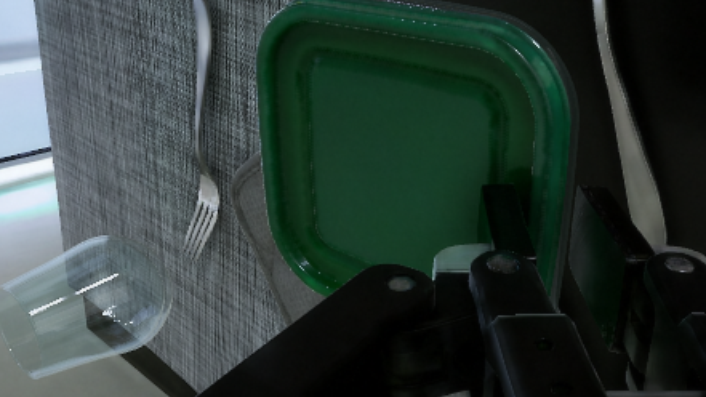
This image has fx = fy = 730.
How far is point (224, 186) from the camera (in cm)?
49.2
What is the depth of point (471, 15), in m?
0.162
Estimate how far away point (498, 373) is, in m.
0.101
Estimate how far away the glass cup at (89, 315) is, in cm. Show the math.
Actual span ≈ 8.2 cm
Endpoints: (59, 254), (110, 356)
Span in pixels = √((110 − 59)² + (356 − 254)²) = 114 px
Depth = focal length × actual span ÷ span in pixels = 730 × 8.2 ÷ 114 = 52.5 cm
